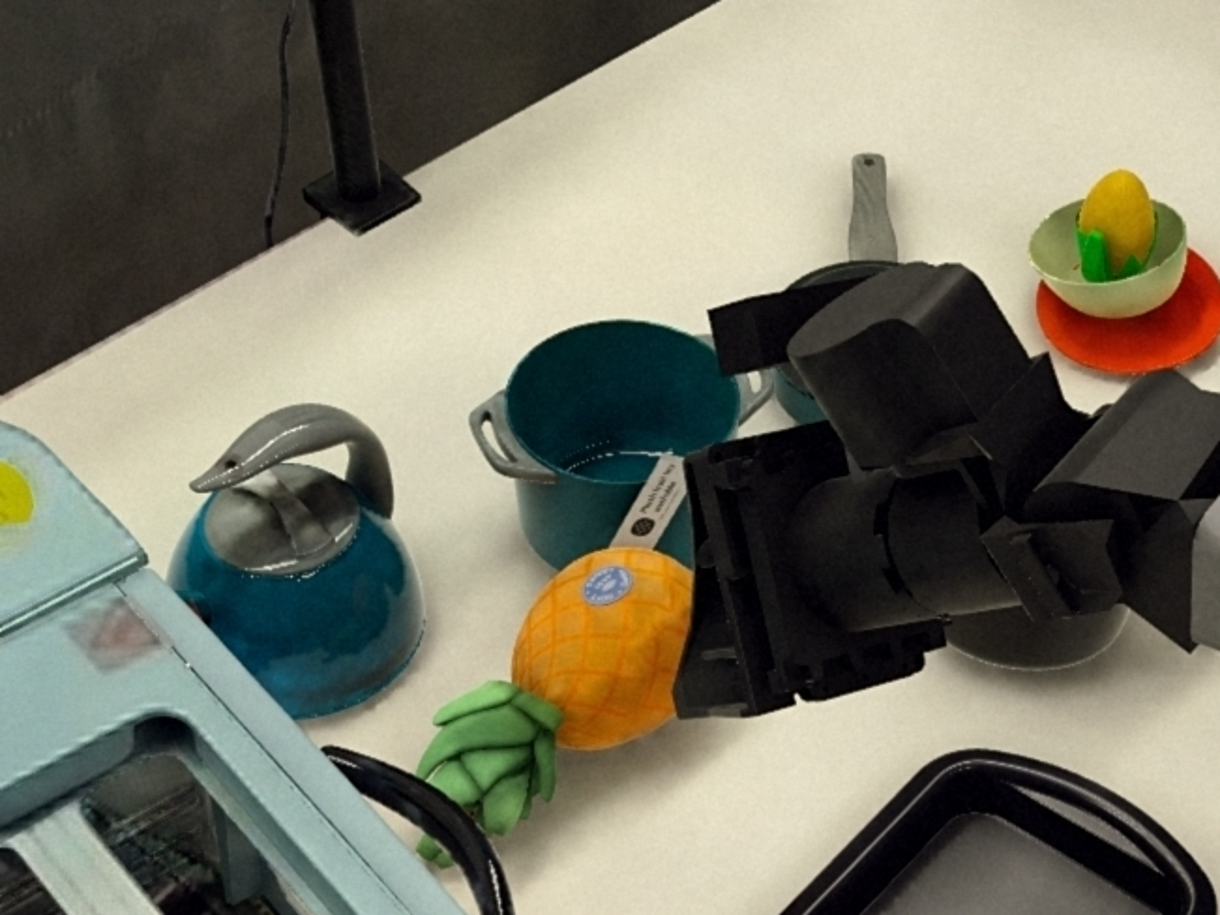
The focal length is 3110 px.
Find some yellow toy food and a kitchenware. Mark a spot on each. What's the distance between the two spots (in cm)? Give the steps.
Yellow toy food: at (1114, 244), depth ≈ 161.3 cm
Kitchenware: at (291, 522), depth ≈ 143.2 cm
Difference in the image plane ≈ 42.9 cm
Depth difference = 161.3 - 143.2 = 18.1 cm
Distance = √(difference in the image plane² + depth difference²) = √(42.9² + 18.1²) = 46.6 cm
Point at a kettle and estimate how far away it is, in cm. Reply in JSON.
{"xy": [338, 649], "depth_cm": 144.5}
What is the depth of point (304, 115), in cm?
238.6
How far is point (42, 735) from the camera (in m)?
1.192
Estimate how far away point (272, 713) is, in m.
1.207
